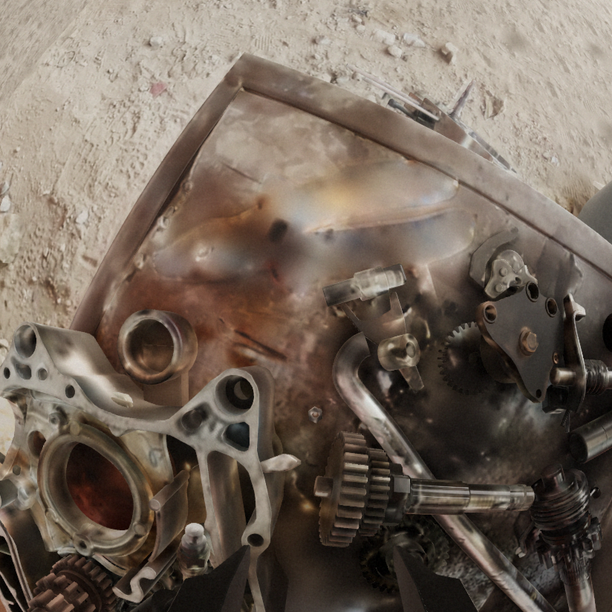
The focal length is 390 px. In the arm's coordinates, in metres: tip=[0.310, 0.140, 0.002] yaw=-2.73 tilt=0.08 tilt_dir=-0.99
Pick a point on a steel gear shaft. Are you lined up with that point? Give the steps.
Steel gear shaft: pixel (350, 495)
Where the gripper would land: (322, 491)
Gap right in the picture: about 0.013 m
Gap up in the picture: about 0.004 m
Picture right, in the arm's axes = (cos(yaw), sin(yaw)) = (cos(-2.73), sin(-2.73)) = (-0.916, -0.400)
Picture up, in the arm's axes = (-sin(yaw), cos(yaw)) = (0.400, -0.916)
Move = gap right * picture right + gap up * picture up = 0.013 * (-0.916, -0.400) + 0.004 * (0.400, -0.916) = (-0.010, -0.009) m
Target = tip + move = (0.310, 0.140) + (-0.010, -0.009) = (0.300, 0.131) m
Distance to move = sqrt((-0.010)^2 + (-0.009)^2) = 0.013 m
Lined up (within 0.02 m)? 0.013 < 0.02, so yes
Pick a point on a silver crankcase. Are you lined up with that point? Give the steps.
Silver crankcase: pixel (66, 385)
Where the gripper would land: (322, 491)
Gap right in the picture: about -0.127 m
Gap up in the picture: about 0.050 m
Picture right, in the arm's axes = (cos(yaw), sin(yaw)) = (cos(-2.73), sin(-2.73)) = (-0.916, -0.400)
Picture up, in the arm's axes = (-sin(yaw), cos(yaw)) = (0.400, -0.916)
Move = gap right * picture right + gap up * picture up = -0.127 * (-0.916, -0.400) + 0.050 * (0.400, -0.916) = (0.136, 0.005) m
Target = tip + move = (0.310, 0.140) + (0.136, 0.005) = (0.446, 0.145) m
Distance to move = sqrt(0.136^2 + 0.005^2) = 0.136 m
Lined up (within 0.02 m)? 0.136 >= 0.02, so no
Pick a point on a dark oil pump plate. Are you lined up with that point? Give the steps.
Dark oil pump plate: pixel (516, 319)
Where the gripper would land: (322, 491)
Gap right in the picture: about 0.110 m
Gap up in the picture: about 0.086 m
Picture right, in the arm's axes = (cos(yaw), sin(yaw)) = (cos(-2.73), sin(-2.73)) = (-0.916, -0.400)
Picture up, in the arm's axes = (-sin(yaw), cos(yaw)) = (0.400, -0.916)
Move = gap right * picture right + gap up * picture up = 0.110 * (-0.916, -0.400) + 0.086 * (0.400, -0.916) = (-0.066, -0.123) m
Target = tip + move = (0.310, 0.140) + (-0.066, -0.123) = (0.244, 0.017) m
Distance to move = sqrt((-0.066)^2 + (-0.123)^2) = 0.140 m
Lined up (within 0.02 m)? 0.140 >= 0.02, so no
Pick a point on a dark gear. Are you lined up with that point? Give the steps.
Dark gear: pixel (465, 340)
Where the gripper would land: (322, 491)
Gap right in the picture: about 0.085 m
Gap up in the picture: about 0.077 m
Picture right, in the arm's axes = (cos(yaw), sin(yaw)) = (cos(-2.73), sin(-2.73)) = (-0.916, -0.400)
Picture up, in the arm's axes = (-sin(yaw), cos(yaw)) = (0.400, -0.916)
Move = gap right * picture right + gap up * picture up = 0.085 * (-0.916, -0.400) + 0.077 * (0.400, -0.916) = (-0.047, -0.105) m
Target = tip + move = (0.310, 0.140) + (-0.047, -0.105) = (0.263, 0.035) m
Distance to move = sqrt((-0.047)^2 + (-0.105)^2) = 0.115 m
Lined up (within 0.02 m)? 0.115 >= 0.02, so no
